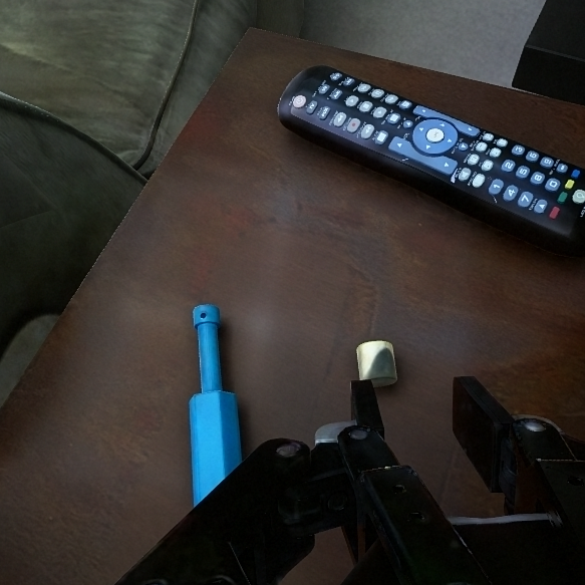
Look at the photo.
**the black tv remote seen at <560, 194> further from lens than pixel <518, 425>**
Yes

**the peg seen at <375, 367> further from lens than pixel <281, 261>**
No

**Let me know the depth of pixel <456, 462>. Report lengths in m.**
Approx. 0.228 m

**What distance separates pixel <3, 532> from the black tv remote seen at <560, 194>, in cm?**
Approx. 32.9 cm

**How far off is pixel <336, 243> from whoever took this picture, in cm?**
Approx. 28.7 cm

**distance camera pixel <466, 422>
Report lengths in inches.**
Approx. 5.9 in

